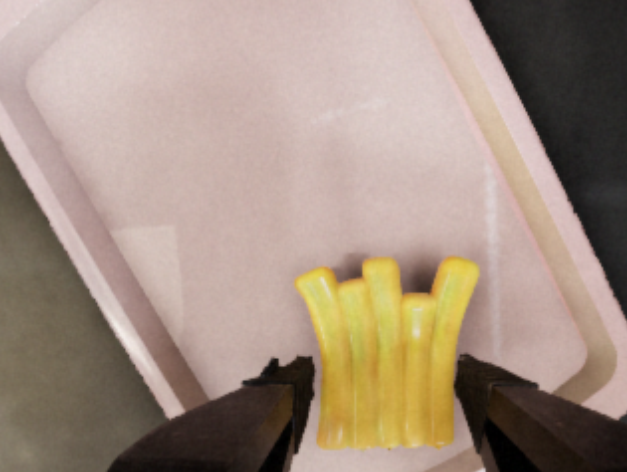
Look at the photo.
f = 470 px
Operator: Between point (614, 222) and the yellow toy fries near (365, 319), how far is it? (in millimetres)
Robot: approximately 93 millimetres
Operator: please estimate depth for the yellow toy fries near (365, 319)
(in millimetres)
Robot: approximately 137 millimetres
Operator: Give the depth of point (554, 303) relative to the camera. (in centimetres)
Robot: approximately 15 centimetres
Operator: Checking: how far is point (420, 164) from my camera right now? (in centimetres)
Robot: approximately 16 centimetres
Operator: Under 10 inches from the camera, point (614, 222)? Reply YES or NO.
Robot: YES
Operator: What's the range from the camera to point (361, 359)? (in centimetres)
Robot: approximately 14 centimetres
